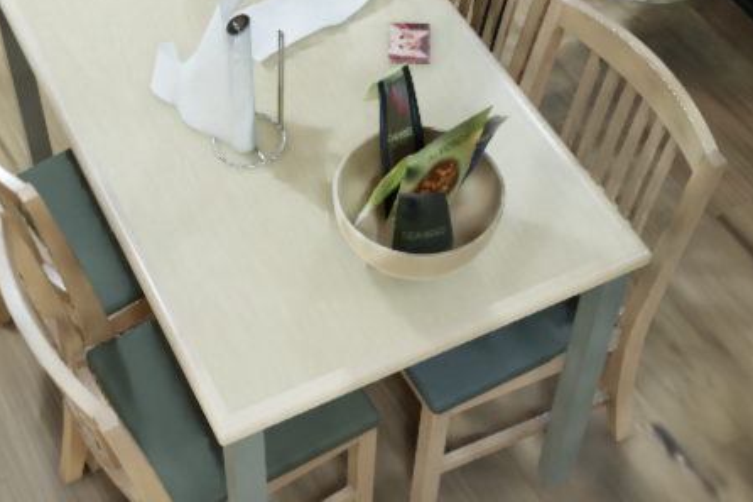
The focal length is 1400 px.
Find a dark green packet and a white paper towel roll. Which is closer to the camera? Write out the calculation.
Dark green packet: at (419, 235), depth ≈ 203.9 cm
White paper towel roll: at (222, 109), depth ≈ 231.5 cm
Depths: 203.9 < 231.5
Answer: dark green packet
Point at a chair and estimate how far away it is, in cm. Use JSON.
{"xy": [620, 384], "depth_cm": 266.2}
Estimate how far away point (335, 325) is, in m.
2.135
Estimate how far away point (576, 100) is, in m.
2.545
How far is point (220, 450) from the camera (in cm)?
236.6
